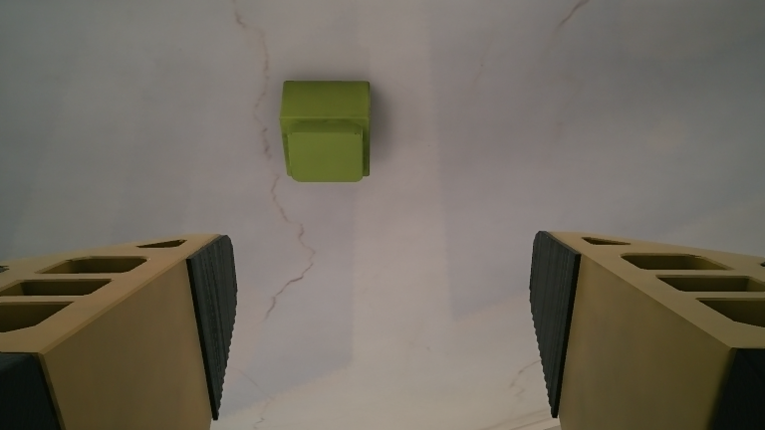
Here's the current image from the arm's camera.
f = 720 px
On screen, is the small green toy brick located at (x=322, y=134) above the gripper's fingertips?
Yes

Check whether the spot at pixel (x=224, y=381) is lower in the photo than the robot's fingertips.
Yes

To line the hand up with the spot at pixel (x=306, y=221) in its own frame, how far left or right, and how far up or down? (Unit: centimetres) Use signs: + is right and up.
[-4, -10]

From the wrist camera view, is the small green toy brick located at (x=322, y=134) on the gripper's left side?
Yes

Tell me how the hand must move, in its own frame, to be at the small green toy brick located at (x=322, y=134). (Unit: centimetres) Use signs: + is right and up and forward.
[-2, -3, 13]

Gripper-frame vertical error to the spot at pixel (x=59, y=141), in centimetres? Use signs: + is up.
-5

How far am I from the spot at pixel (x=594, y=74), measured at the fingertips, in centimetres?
17

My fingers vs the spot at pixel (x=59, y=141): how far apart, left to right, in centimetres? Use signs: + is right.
-13

